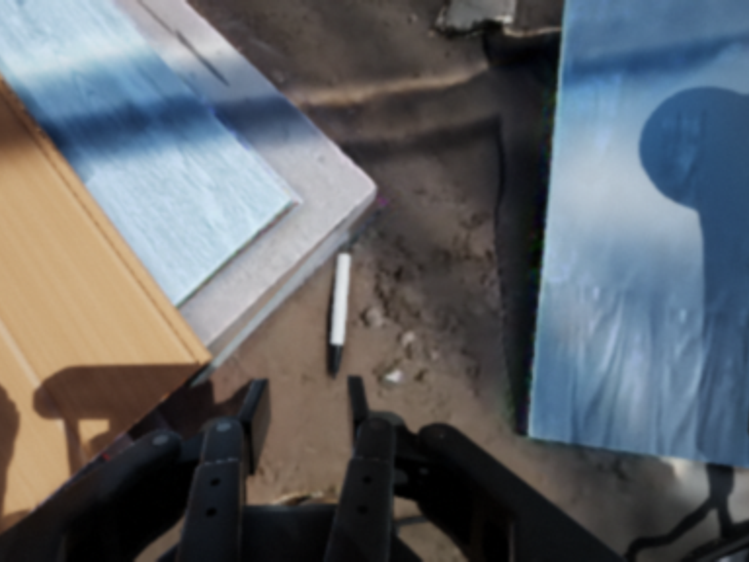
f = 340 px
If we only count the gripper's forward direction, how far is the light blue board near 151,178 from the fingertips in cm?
Approx. 10.7 cm
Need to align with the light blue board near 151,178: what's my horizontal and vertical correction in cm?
Left 12.0 cm, then up 11.4 cm
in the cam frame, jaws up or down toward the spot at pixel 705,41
Up
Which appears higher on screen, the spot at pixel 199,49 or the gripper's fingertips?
The spot at pixel 199,49
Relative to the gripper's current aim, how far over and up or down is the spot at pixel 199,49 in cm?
Left 9.4 cm, then up 22.1 cm
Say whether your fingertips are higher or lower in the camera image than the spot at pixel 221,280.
Lower
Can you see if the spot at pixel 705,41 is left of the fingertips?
Nope
